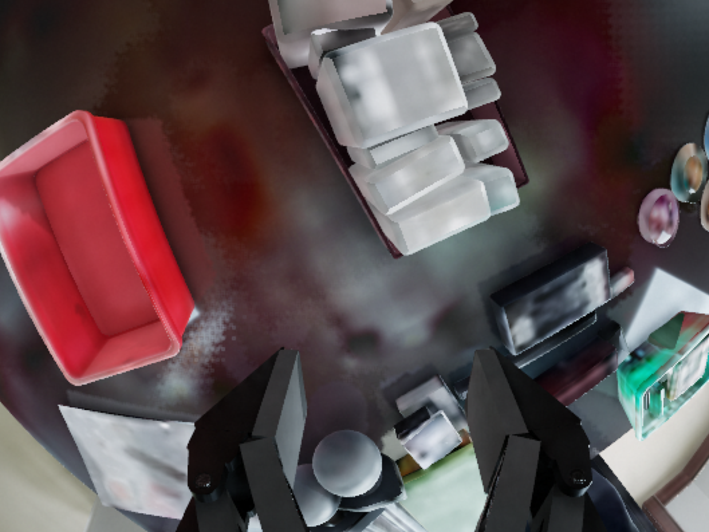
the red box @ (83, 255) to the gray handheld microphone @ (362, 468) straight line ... 250 millimeters
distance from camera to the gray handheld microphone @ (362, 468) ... 248 millimeters
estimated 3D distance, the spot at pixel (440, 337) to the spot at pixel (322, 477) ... 140 millimeters
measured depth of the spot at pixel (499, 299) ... 263 millimeters
